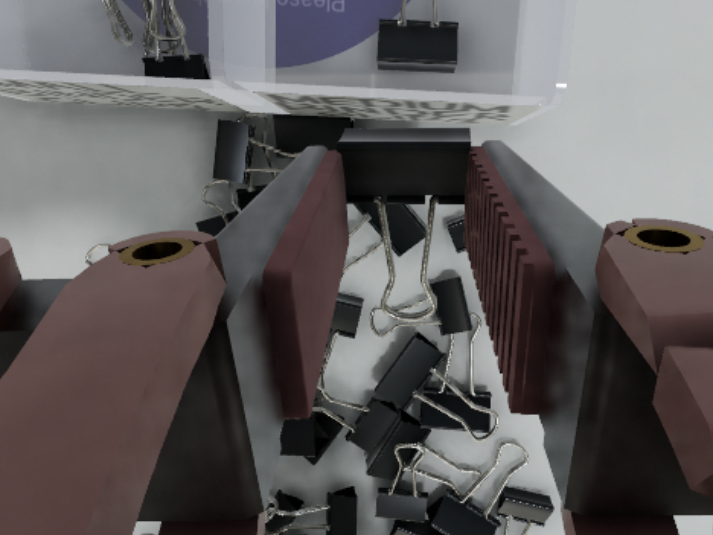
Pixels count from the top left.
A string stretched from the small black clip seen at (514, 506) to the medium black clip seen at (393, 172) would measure 15.1 centimetres.
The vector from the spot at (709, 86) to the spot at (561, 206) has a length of 15.2 centimetres.
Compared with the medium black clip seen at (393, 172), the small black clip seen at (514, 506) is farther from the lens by 9.1 centimetres.
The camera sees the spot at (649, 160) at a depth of 18.2 centimetres.
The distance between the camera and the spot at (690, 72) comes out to 17.7 centimetres.
